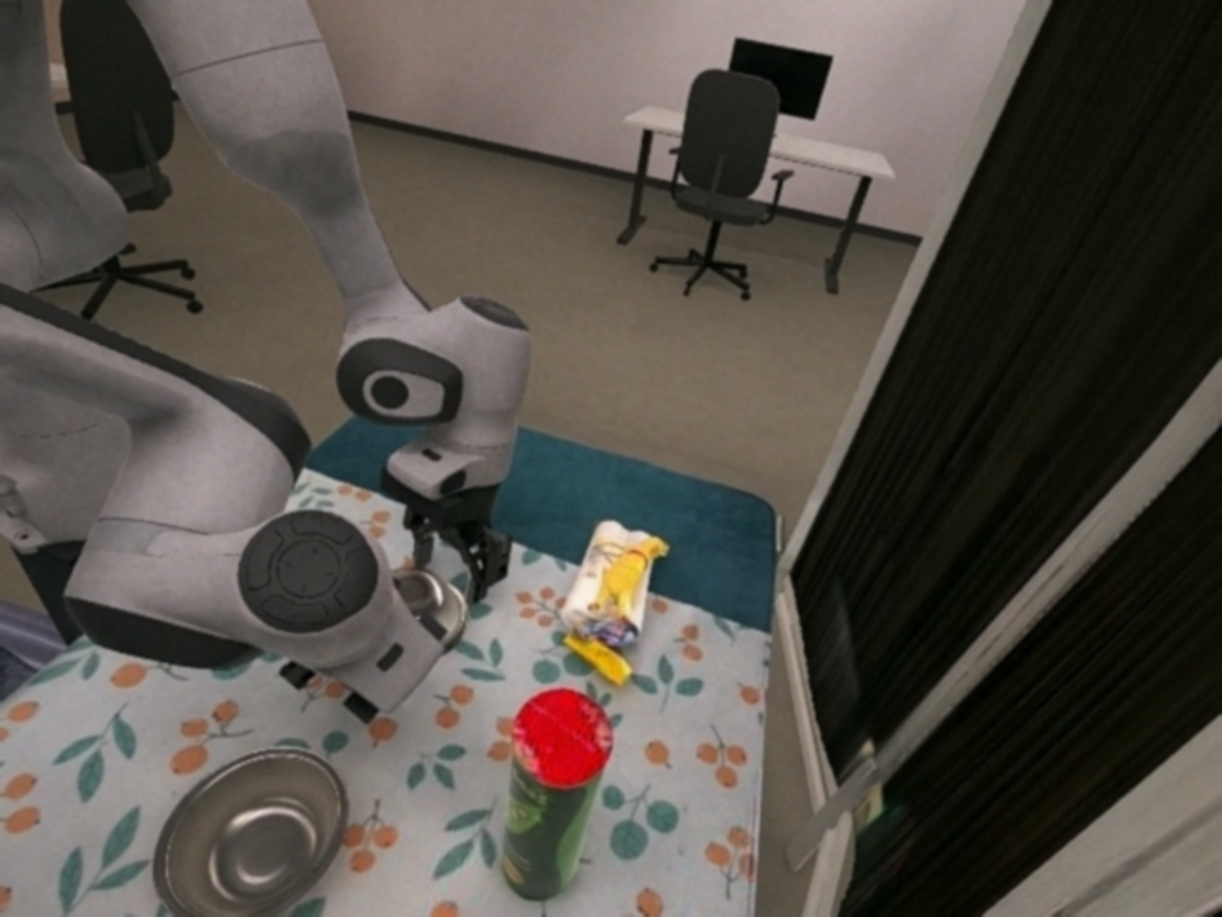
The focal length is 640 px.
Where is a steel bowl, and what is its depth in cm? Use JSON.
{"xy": [273, 822], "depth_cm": 53.9}
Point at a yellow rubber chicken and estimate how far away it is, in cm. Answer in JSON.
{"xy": [619, 585], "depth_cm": 72.8}
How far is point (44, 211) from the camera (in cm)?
58.8
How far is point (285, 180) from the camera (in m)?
0.50
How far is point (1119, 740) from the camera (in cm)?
48.8
